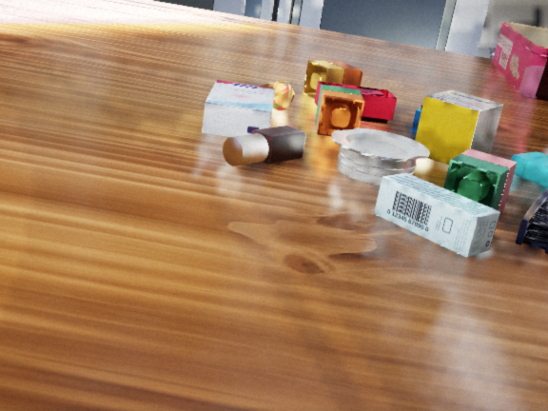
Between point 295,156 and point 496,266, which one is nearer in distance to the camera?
point 496,266

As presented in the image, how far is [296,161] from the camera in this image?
523 millimetres

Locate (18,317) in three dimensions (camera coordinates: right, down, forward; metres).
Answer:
(-0.095, 0.042, 0.289)

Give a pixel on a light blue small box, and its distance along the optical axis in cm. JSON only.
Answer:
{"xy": [453, 210], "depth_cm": 40.9}

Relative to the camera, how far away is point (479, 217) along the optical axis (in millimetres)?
400

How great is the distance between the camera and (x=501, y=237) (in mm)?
445

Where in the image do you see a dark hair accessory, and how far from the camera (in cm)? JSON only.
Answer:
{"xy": [545, 215], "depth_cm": 45.0}

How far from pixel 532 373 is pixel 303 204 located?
0.586 feet

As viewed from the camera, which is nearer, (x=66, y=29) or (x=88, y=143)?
(x=88, y=143)

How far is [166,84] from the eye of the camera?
675 mm

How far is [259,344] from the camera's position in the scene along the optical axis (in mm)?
296

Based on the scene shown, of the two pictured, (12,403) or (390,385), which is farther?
(390,385)

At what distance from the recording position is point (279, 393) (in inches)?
10.56

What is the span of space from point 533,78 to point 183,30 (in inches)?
16.58

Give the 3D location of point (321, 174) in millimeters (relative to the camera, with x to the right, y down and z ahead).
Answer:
(31, -20, 504)

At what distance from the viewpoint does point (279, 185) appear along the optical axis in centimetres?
47.0

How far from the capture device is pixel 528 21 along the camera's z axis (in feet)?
6.886

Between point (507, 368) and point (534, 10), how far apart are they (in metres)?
1.975

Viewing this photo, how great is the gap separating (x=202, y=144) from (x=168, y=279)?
205 mm

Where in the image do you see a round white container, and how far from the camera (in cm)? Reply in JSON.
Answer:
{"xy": [393, 152], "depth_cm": 51.2}
